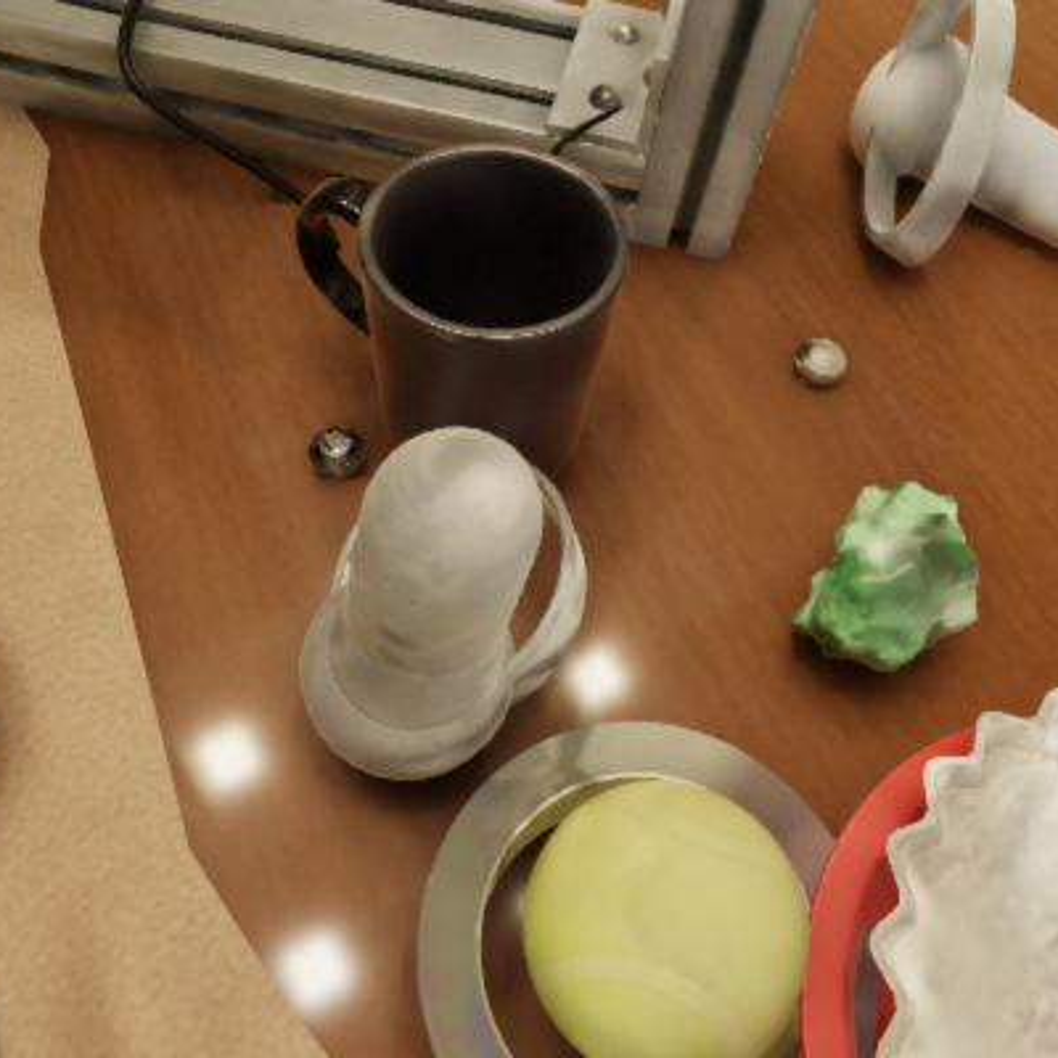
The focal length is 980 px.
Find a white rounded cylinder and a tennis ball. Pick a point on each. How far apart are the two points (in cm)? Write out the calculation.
White rounded cylinder: at (406, 641), depth ≈ 20.3 cm
Tennis ball: at (683, 974), depth ≈ 19.6 cm
Difference in the image plane ≈ 8.7 cm
Depth difference = 20.3 − 19.6 = 0.7 cm
Total distance = √(difference in the image plane² + depth difference²) = √(8.7² + 0.7²) = 8.7 cm
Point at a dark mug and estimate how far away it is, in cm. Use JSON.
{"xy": [480, 297], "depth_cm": 32.7}
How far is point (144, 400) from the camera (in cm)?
33.2
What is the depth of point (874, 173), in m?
0.390
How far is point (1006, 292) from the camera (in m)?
0.383
